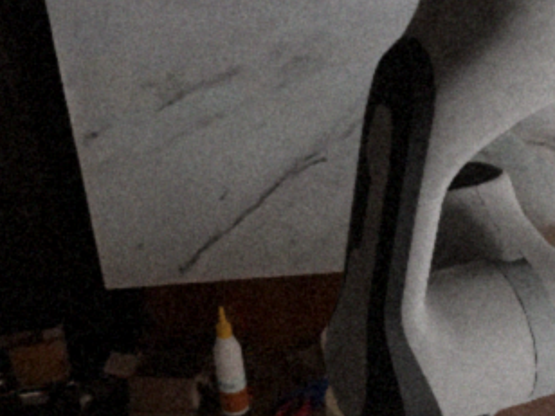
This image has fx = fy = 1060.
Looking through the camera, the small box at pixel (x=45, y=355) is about 2.22 m away.
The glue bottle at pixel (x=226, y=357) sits 2.02 m from the camera.
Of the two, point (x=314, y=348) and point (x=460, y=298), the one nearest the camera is point (x=460, y=298).
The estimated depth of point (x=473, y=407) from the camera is 0.65 m.
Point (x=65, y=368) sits 2.23 m from the camera.
